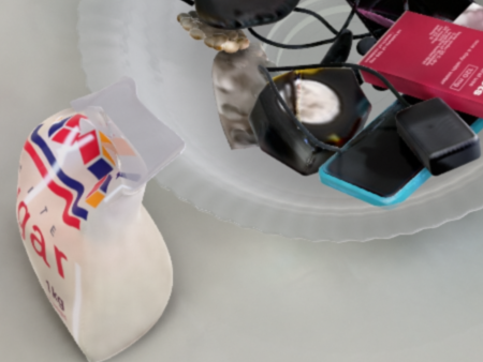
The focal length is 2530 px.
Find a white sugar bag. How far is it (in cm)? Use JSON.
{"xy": [82, 165], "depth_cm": 173.8}
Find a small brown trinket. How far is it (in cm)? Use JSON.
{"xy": [219, 44], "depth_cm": 185.7}
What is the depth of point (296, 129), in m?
1.791
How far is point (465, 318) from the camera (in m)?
1.777
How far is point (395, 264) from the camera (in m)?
1.806
